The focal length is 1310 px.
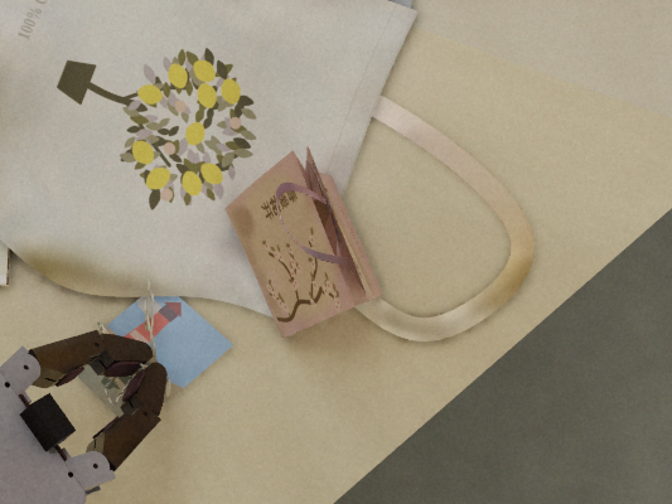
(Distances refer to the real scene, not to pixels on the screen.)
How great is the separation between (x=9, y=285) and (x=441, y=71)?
506 mm

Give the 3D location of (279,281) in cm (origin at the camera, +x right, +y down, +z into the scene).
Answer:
(-5.6, 2.9, 129.1)

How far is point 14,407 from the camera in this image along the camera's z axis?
113.8 centimetres

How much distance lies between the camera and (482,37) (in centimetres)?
140.3

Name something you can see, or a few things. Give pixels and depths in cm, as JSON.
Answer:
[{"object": "pink gift bag", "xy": [289, 269], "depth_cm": 126.0}]

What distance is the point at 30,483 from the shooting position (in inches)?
43.75

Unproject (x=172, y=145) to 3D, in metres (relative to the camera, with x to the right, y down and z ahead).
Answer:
(-0.171, -0.111, 1.372)

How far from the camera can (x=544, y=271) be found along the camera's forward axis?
138.5 cm

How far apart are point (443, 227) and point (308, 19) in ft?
0.857

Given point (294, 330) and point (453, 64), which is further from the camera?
point (453, 64)

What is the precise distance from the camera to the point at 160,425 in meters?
1.353

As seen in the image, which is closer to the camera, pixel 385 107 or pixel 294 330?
pixel 294 330

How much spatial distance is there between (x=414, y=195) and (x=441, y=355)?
17.1 centimetres

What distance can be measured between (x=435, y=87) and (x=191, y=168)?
10.74 inches

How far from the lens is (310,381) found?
53.70 inches

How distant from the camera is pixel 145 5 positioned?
138.1 cm

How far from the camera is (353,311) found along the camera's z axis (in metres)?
1.372
